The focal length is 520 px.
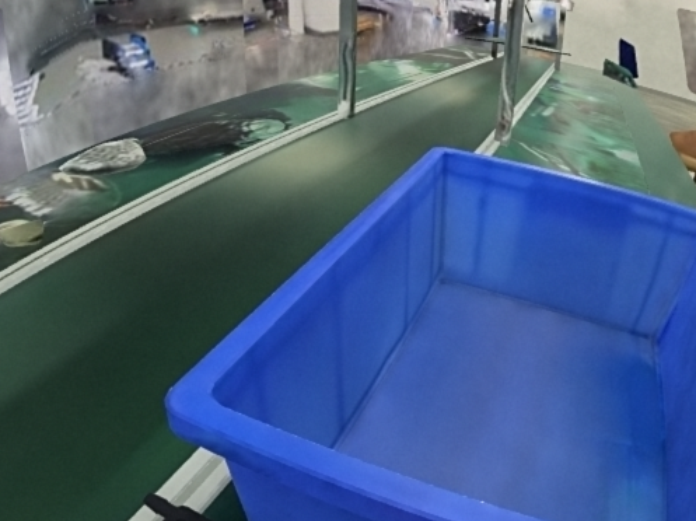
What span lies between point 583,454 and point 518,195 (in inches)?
11.55

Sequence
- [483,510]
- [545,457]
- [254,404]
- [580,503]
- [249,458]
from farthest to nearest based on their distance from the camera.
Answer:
[545,457], [580,503], [254,404], [249,458], [483,510]

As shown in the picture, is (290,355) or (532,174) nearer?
(290,355)

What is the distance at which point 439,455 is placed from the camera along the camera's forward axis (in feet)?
1.300

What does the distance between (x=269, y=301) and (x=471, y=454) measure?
22.4cm

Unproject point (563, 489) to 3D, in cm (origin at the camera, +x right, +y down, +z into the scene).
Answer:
(17.8, 17.9, 36.5)

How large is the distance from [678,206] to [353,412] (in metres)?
0.420

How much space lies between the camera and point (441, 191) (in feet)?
1.945

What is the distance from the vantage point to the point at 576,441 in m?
0.411

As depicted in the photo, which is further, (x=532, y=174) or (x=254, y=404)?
(x=532, y=174)

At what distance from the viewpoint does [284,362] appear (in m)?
0.298

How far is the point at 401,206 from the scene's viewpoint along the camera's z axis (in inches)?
18.16

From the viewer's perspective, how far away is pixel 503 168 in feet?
1.858

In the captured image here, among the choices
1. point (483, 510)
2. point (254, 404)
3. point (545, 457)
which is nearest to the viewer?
point (483, 510)

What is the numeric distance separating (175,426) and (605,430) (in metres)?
0.387

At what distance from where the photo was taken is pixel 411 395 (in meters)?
0.458

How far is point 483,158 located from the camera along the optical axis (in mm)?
572

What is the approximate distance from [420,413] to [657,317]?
330 mm

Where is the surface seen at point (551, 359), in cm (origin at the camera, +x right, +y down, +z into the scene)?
(21.6, 10.0, 51.3)

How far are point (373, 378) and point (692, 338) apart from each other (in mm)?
327

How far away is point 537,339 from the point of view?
542 millimetres

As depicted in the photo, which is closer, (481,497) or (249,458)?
(249,458)

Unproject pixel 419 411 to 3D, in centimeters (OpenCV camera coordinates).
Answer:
(6.4, 13.1, 44.1)
